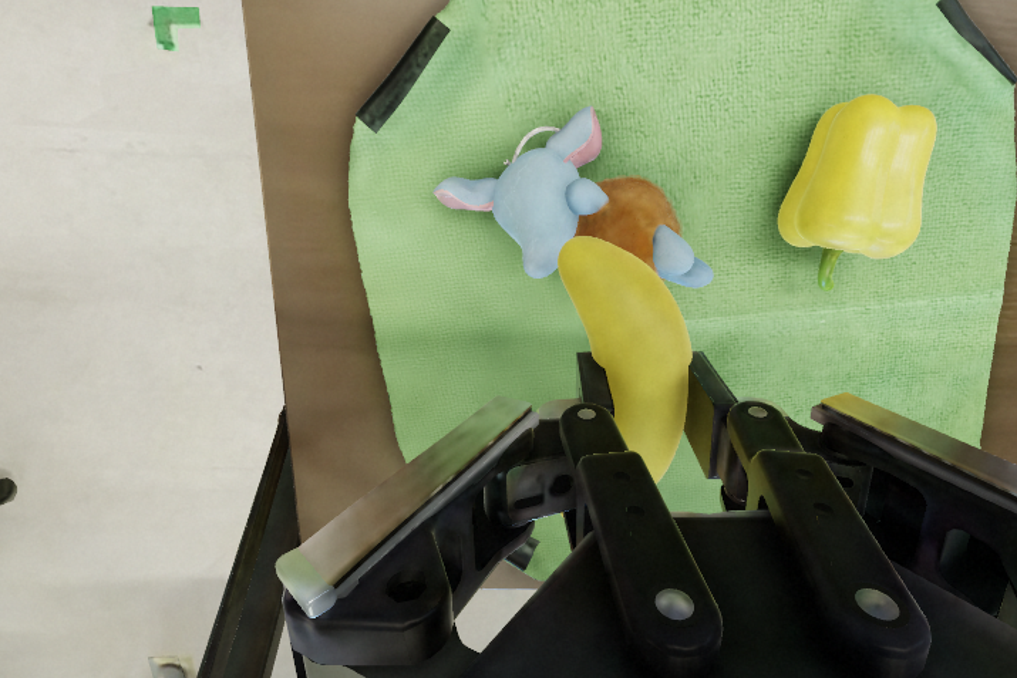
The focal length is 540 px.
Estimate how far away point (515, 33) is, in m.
0.211
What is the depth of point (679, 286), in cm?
24.8
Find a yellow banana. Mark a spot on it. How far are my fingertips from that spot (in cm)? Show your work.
Where the fingertips would meet: pixel (638, 380), depth ≈ 16.9 cm
Yellow banana: pixel (602, 273), depth ≈ 14.8 cm
Forward = object depth - fingertip depth = 14.8 - 16.9 = -2.1 cm
Right of the fingertips ≈ -1.3 cm
Down from the fingertips ≈ -3.2 cm
Straight-line distance = sqrt(forward^2 + right^2 + down^2) = sqrt((-2.1)^2 + (-1.3)^2 + (-3.2)^2) = 4.0 cm
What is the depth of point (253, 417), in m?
1.051
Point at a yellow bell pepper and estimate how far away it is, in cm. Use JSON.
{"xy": [832, 195], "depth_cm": 19.8}
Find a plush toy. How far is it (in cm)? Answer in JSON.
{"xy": [633, 211], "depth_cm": 19.7}
